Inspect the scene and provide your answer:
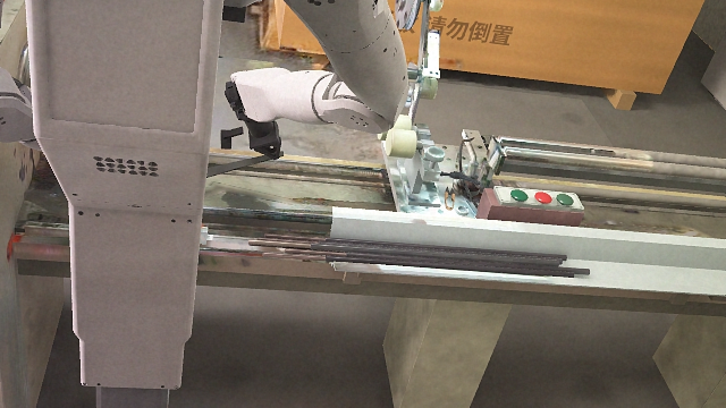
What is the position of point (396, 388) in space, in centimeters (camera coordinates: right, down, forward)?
(10.2, 56.3, 237.1)

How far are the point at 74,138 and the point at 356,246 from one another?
0.944 metres

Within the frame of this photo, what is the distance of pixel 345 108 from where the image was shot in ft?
4.429

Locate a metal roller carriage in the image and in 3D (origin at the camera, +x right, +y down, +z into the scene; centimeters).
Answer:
(470, 166), at (27.3, -9.7, 197.6)

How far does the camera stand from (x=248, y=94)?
1608 mm

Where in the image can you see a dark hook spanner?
[237, 163]

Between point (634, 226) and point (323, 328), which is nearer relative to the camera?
point (634, 226)

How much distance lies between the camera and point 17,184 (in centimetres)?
171.1

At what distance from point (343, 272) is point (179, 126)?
106.3 cm

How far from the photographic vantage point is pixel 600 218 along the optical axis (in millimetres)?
2203

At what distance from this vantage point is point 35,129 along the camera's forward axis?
0.821 m

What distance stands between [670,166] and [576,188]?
0.278 metres

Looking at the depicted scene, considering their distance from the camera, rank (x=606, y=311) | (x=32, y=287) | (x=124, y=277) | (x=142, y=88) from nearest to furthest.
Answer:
(x=142, y=88) → (x=124, y=277) → (x=32, y=287) → (x=606, y=311)

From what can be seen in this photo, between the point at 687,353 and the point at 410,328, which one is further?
the point at 687,353

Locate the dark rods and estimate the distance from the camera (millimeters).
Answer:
(501, 252), 1817 millimeters

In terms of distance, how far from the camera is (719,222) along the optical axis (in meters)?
2.308

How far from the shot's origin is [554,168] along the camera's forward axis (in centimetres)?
200.6

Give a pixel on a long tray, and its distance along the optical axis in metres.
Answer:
(643,261), 1.908 metres

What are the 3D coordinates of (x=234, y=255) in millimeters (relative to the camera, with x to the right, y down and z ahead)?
(-298, 120, 1797)

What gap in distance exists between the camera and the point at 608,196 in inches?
88.11

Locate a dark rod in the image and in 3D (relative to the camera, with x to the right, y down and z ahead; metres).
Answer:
(534, 263), at (0.397, 0.138, 1.794)

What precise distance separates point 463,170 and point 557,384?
98.9cm
